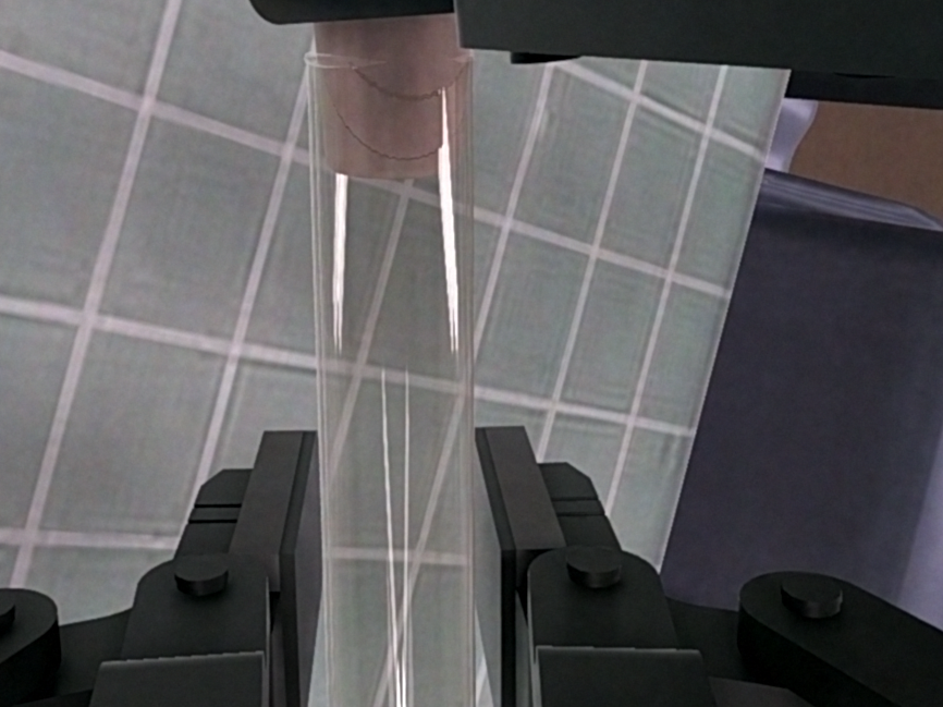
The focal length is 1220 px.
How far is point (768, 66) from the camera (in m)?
0.05
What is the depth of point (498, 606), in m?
0.12
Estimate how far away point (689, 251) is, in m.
0.39
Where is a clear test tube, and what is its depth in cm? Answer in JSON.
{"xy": [406, 631], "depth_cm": 14.4}
